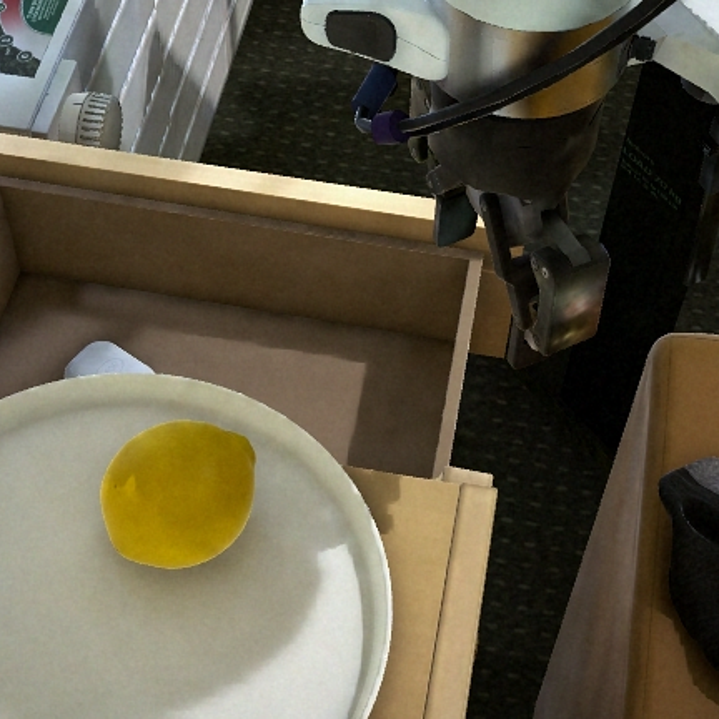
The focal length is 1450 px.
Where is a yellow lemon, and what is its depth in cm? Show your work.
Location: (195, 511)
Opposite edges: (100, 490), (252, 498)
Size in pixels = sqrt((252 - 100)^2 + (498 - 490)^2) = 152 px
Real size: about 7.1 cm
Depth = focal length * real size / size in pixels = 1450 * 7.1 / 152 = 67.7 cm
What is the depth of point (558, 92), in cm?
55.9
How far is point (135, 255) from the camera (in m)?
1.001
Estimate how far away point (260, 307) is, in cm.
102.4
